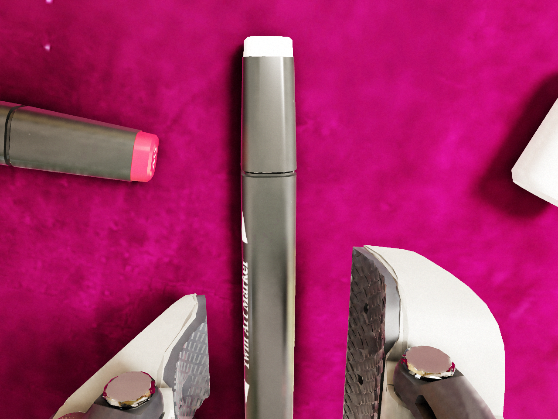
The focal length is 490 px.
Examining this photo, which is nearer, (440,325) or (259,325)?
(440,325)

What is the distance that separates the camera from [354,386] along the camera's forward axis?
11.0 centimetres

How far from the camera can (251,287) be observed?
13.2 cm

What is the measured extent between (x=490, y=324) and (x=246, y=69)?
0.077 metres

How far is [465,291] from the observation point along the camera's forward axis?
8.6 cm

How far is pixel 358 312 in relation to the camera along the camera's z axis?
0.341 ft

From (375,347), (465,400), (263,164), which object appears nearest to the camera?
(465,400)

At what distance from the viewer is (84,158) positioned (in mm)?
118

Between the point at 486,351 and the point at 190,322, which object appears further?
the point at 190,322

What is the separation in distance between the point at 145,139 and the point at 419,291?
7.5 cm

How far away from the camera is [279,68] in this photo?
117 mm

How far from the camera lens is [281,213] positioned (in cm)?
12.6

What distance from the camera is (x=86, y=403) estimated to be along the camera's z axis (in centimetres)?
8.5

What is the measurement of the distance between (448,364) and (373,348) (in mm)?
28

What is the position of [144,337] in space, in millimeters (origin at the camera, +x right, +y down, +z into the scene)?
(-28, 27, 102)

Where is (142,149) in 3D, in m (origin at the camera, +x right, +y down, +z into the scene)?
(-0.034, -0.015, 0.119)
